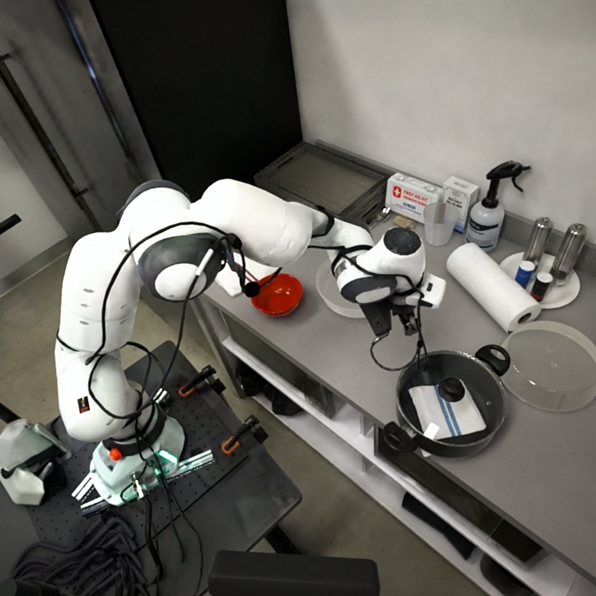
For the translucent cup, the width is 11cm.
The picture puts the spray bottle at <484, 234> at a depth of 143cm.
The 3D distance between the black pot at <410, 443> and the glass lid at <451, 410> comes to 12cm.
